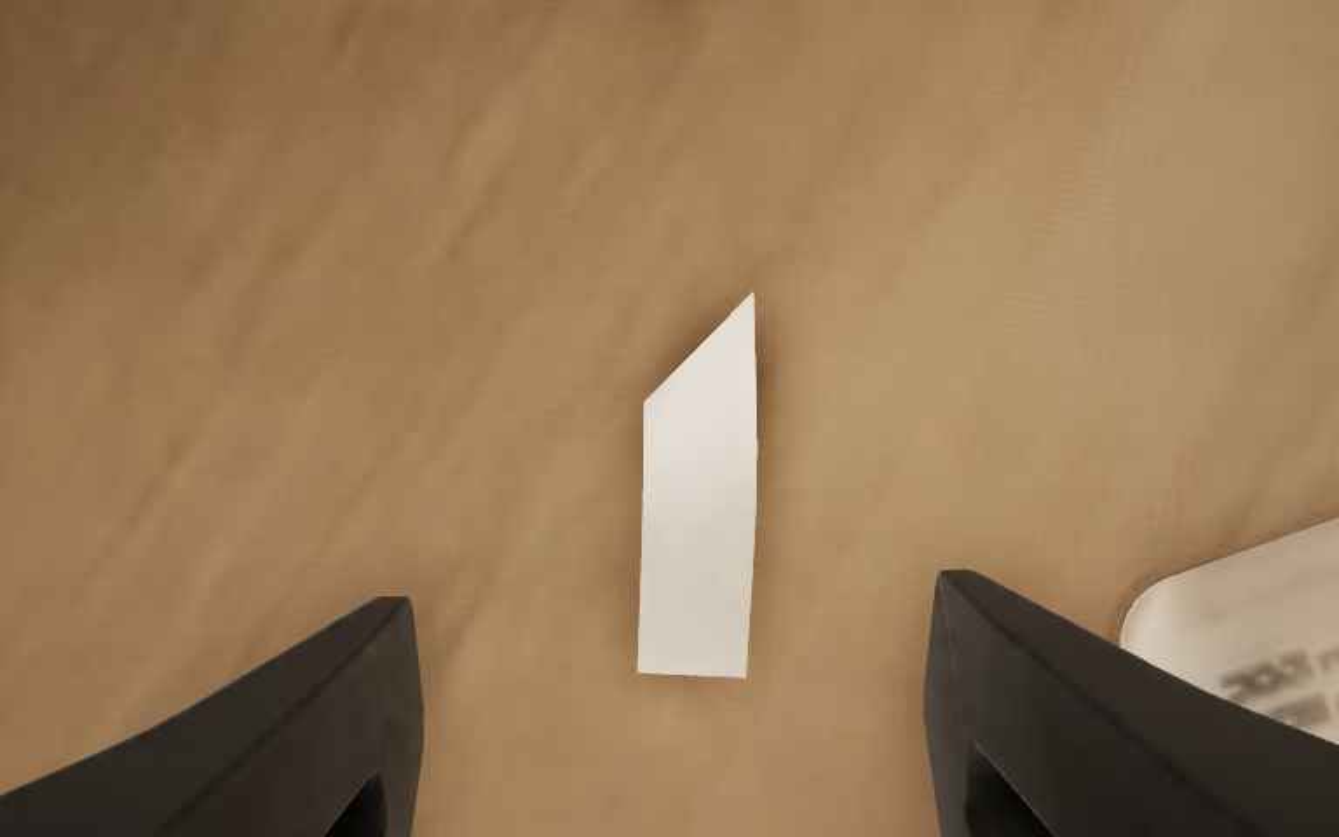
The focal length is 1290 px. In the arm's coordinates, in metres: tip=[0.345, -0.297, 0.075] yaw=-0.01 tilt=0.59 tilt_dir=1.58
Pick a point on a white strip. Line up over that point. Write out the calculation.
White strip: at (705, 592)
Going straight down, the gripper lands at: (674, 638)
Error right in the image ≈ 0.004 m
Error up in the image ≈ 0.005 m
Image right, in the arm's axes = (cos(yaw), sin(yaw)) = (cos(-0.01), sin(-0.01)) = (1.000, -0.010)
Image up, in the arm's axes = (-sin(yaw), cos(yaw)) = (0.010, 1.000)
Move = error right · image right + error up · image up = 0.004 · (1.000, -0.010) + 0.005 · (0.010, 1.000) = (0.004, 0.005) m
Goal = tip + move = (0.345, -0.297) + (0.004, 0.005) = (0.349, -0.292) m
Length of the move = √(0.004² + 0.005²) = 0.006 m
Lined up to begin with (within 0.02 m)? 0.006 < 0.02, so yes
